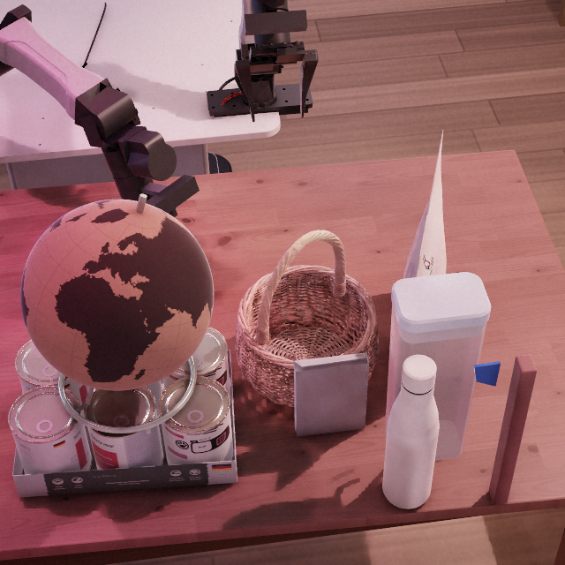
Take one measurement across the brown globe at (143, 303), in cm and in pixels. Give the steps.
Real size ≈ 23.2 cm
Edges: (40, 353), (210, 271)
Size in pixels = sqrt((210 - 40)^2 + (353 - 271)^2) = 189 px
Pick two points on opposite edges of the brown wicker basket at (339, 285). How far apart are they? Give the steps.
Real size ≈ 21.6 cm
Edges: (236, 357), (367, 291)
Size in pixels = sqrt((367 - 236)^2 + (357 - 291)^2) = 147 px
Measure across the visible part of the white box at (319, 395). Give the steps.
Real size ≈ 10.4 cm
Edges: (293, 398), (367, 390)
Size in pixels = sqrt((367 - 293)^2 + (398 - 390)^2) = 74 px
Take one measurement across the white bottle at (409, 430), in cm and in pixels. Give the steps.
Real size ≈ 6.7 cm
Edges: (386, 428), (438, 434)
Size in pixels = sqrt((438 - 386)^2 + (434 - 428)^2) = 52 px
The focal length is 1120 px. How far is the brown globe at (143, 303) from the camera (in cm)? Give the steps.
Depth = focal length * real size / size in pixels = 1120 * 23.2 / 189 = 137.5 cm
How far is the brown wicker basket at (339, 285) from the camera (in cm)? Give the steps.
Depth = focal length * real size / size in pixels = 1120 * 21.6 / 147 = 164.6 cm
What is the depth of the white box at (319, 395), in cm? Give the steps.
Depth = focal length * real size / size in pixels = 1120 * 10.4 / 74 = 157.4 cm
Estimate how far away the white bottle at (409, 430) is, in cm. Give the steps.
Depth = focal length * real size / size in pixels = 1120 * 6.7 / 52 = 144.3 cm
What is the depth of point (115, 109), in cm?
168.8
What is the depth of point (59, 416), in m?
1.52
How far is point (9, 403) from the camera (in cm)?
168.2
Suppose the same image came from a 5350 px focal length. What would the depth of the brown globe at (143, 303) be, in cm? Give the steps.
Depth = focal length * real size / size in pixels = 5350 * 23.2 / 189 = 656.7 cm
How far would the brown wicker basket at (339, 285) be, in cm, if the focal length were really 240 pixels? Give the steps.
Depth = focal length * real size / size in pixels = 240 * 21.6 / 147 = 35.3 cm
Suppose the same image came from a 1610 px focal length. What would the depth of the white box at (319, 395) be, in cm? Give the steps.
Depth = focal length * real size / size in pixels = 1610 * 10.4 / 74 = 226.3 cm
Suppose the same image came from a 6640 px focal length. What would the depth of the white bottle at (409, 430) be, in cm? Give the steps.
Depth = focal length * real size / size in pixels = 6640 * 6.7 / 52 = 855.5 cm
